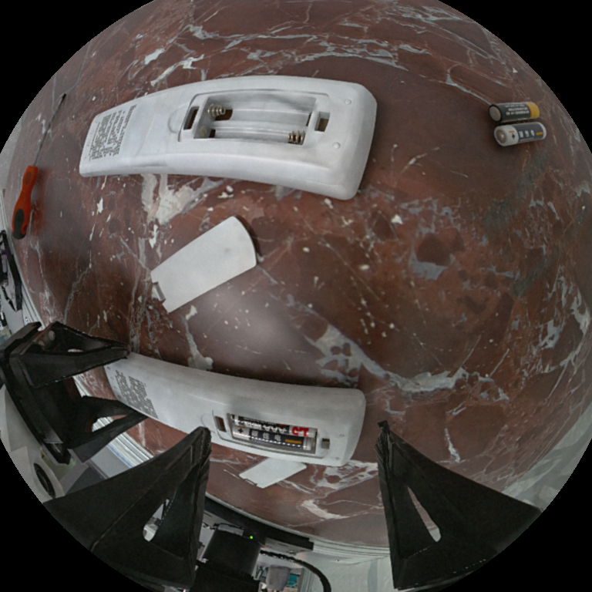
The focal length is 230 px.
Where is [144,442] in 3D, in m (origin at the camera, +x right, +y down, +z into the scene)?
(-0.162, 0.156, 0.168)

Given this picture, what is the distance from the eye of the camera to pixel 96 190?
0.344ft

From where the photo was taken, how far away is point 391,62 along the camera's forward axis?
62mm

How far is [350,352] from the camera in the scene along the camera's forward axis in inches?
4.03

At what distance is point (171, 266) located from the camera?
0.102 m

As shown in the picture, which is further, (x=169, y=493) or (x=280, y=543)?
(x=280, y=543)

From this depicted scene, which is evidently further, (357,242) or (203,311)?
(203,311)

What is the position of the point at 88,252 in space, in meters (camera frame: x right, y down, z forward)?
(-0.158, -0.033, 0.118)

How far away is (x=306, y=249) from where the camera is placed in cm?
9.4

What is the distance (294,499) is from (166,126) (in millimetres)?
281

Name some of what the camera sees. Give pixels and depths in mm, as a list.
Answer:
- battery (497,137): 60 mm
- white remote control (172,399): 109 mm

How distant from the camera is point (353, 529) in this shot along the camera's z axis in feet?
0.532

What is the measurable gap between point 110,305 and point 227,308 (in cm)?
10.1

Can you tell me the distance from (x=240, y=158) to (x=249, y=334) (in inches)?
3.12

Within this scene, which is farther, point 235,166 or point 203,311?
point 203,311

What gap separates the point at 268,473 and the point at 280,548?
0.740 ft

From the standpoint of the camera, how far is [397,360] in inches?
3.92

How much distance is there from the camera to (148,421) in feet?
0.498
